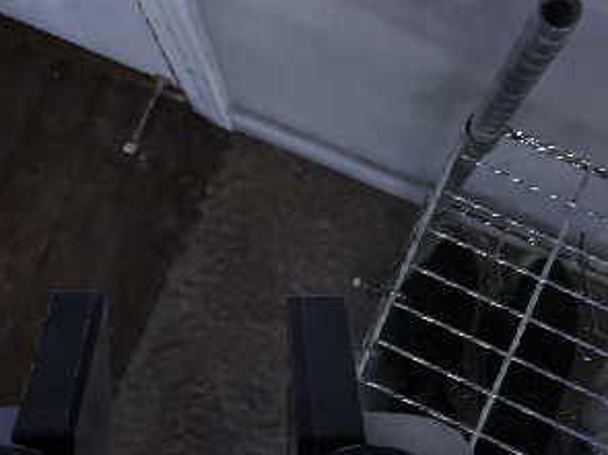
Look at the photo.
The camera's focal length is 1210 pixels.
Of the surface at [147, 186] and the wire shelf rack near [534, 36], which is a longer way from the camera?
surface at [147, 186]
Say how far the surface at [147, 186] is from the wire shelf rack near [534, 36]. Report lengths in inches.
36.6
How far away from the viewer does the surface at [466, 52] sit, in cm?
85.6
